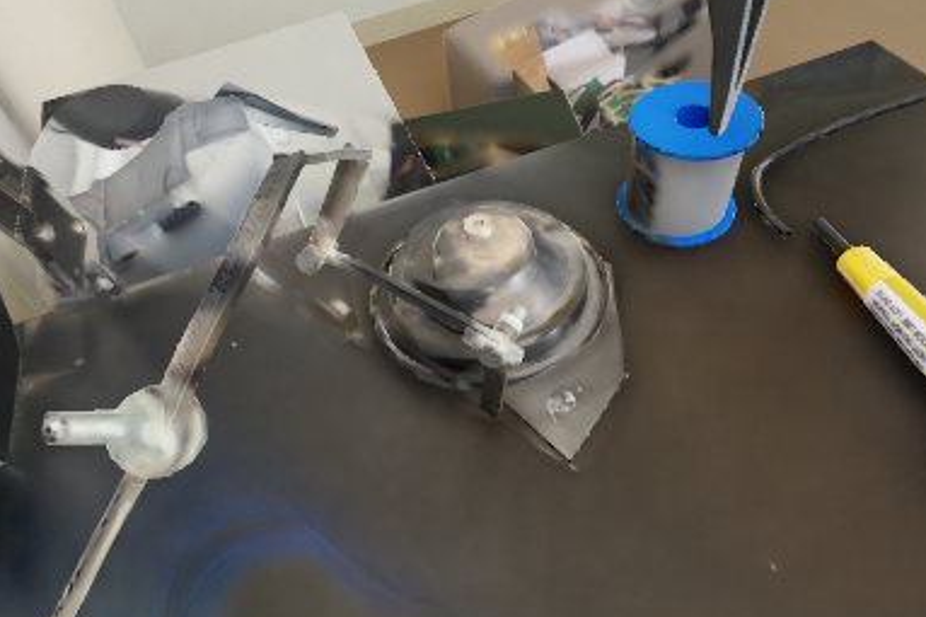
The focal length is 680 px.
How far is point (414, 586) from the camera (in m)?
0.25
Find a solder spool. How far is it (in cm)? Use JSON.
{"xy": [699, 168], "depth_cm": 29.4}
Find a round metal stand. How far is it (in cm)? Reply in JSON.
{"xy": [484, 330], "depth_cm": 21.9}
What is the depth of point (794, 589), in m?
0.23
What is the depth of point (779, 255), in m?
0.32
